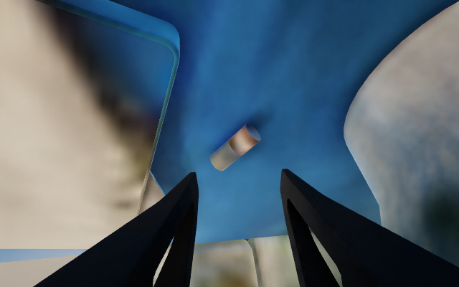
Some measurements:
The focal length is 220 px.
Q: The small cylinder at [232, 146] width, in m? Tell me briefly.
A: About 0.014 meters across.
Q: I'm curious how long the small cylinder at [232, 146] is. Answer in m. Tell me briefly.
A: That's around 0.038 meters.
